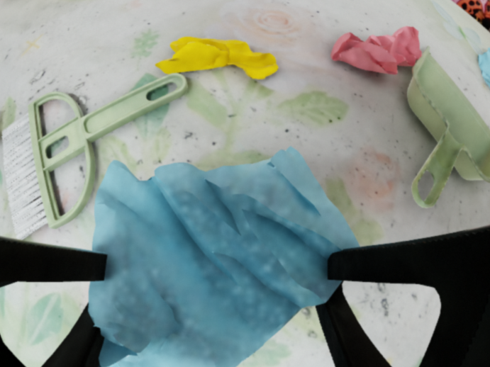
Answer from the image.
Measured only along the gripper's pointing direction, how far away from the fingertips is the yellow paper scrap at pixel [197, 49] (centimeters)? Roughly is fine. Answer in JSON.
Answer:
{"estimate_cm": 8}
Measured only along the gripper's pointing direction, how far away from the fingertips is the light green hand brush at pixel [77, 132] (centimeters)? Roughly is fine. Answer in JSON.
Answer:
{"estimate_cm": 8}
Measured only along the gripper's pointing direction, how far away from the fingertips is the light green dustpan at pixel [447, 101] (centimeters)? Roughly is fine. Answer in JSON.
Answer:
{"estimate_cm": 9}
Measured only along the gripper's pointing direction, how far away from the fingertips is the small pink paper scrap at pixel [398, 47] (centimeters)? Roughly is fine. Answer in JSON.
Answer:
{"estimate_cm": 10}
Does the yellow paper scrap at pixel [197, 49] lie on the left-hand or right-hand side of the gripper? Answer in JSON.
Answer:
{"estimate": "left"}
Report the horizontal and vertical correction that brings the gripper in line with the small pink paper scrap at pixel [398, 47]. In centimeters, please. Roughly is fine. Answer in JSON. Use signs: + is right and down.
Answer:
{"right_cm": 16, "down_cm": -14}
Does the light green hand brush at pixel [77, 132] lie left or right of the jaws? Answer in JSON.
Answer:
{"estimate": "left"}
